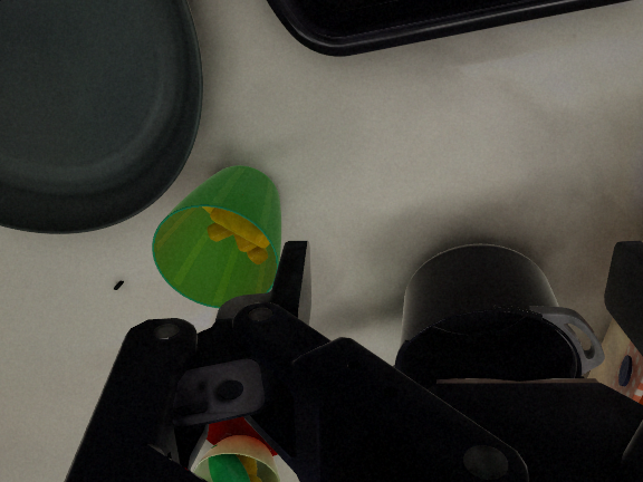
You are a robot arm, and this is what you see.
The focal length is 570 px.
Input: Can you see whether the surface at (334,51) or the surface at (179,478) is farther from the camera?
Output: The surface at (334,51)
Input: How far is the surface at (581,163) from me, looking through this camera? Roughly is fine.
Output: About 37 cm
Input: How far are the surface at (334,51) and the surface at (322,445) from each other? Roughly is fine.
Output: About 26 cm
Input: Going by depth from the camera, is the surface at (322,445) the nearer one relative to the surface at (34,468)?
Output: Yes
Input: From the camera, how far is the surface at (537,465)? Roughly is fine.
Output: About 8 cm
